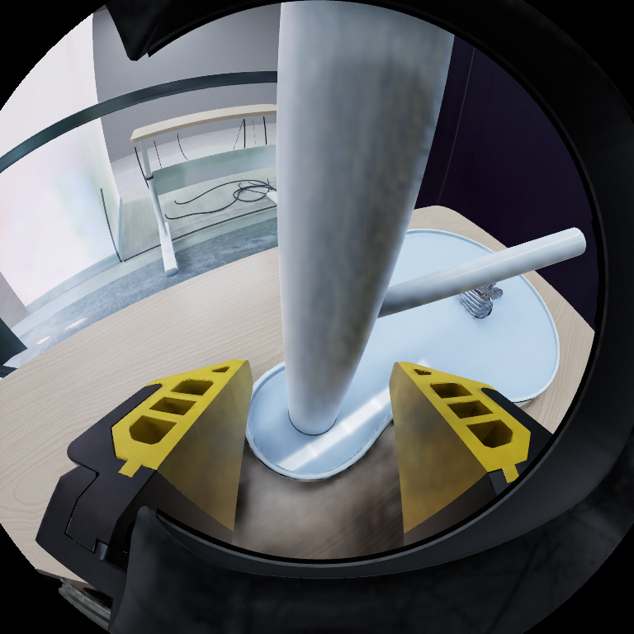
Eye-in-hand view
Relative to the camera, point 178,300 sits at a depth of 160 mm.
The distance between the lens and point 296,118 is 22 mm.
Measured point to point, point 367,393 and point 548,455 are 112 mm apart.
